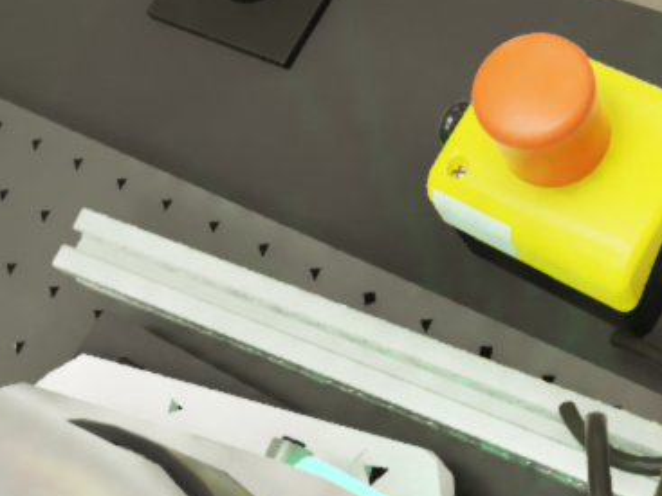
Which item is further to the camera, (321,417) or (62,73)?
(62,73)

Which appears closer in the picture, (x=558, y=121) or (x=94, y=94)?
(x=558, y=121)

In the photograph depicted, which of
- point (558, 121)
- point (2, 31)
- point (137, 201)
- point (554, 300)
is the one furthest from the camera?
point (2, 31)

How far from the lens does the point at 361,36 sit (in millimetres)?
521

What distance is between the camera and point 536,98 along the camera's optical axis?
1.188ft

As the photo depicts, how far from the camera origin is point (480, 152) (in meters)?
0.410

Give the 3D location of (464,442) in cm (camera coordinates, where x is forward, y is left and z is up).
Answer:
(42.2, -4.5, -6.6)

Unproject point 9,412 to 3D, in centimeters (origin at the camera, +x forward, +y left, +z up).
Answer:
(21.8, 5.4, -2.8)

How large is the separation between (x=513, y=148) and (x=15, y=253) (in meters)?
0.246

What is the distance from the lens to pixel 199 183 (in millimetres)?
523

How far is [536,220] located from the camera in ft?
1.295

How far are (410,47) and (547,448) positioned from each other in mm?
194

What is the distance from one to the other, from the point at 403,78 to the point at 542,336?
128 millimetres

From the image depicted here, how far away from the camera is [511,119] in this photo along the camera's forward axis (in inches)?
14.32

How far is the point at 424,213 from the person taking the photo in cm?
47.6

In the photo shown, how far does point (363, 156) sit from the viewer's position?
49.7 centimetres

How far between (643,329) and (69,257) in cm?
21.7

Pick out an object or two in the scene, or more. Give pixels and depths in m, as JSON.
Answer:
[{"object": "emergency stop button", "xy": [552, 143], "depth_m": 0.362}]
